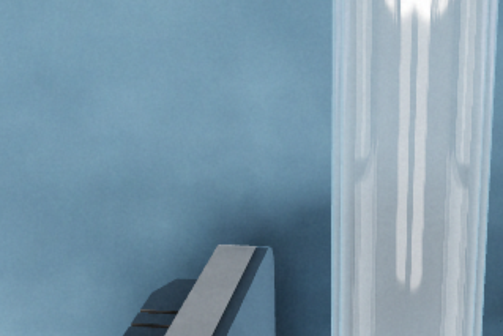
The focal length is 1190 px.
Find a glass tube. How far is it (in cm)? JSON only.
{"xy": [396, 193], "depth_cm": 13.9}
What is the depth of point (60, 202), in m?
0.16
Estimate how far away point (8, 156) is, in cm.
16.0
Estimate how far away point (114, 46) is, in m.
0.15
